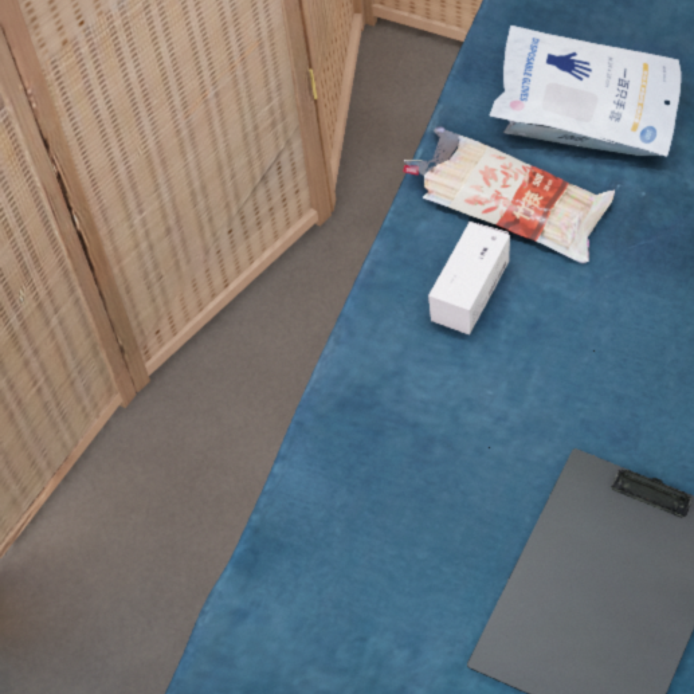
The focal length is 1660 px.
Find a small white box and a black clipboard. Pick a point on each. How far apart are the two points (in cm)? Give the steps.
Small white box: pixel (481, 250), depth: about 216.2 cm
Black clipboard: pixel (627, 551), depth: about 201.0 cm
Offset in the image plane: about 41.6 cm
Depth offset = 216.2 - 201.0 = 15.2 cm
Total distance = sqrt(offset in the image plane^2 + depth offset^2) = sqrt(41.6^2 + 15.2^2) = 44.3 cm
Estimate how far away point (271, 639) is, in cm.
195.3
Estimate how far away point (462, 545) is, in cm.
201.6
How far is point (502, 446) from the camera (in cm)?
208.6
